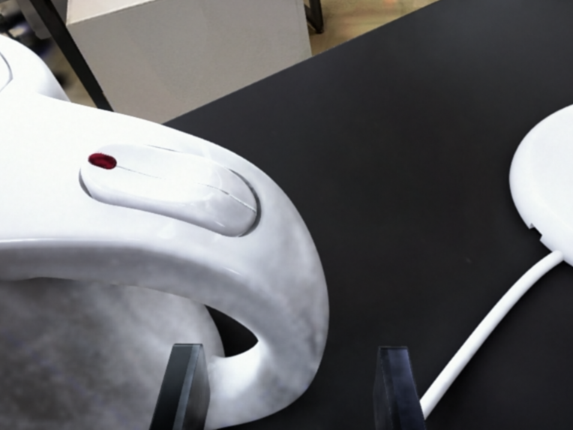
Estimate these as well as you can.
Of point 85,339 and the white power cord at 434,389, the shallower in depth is point 85,339.
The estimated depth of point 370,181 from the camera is 0.29 metres.
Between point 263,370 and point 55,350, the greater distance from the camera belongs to point 263,370.
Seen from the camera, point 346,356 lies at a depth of 0.23 metres.
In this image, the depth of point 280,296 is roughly 0.11 metres.
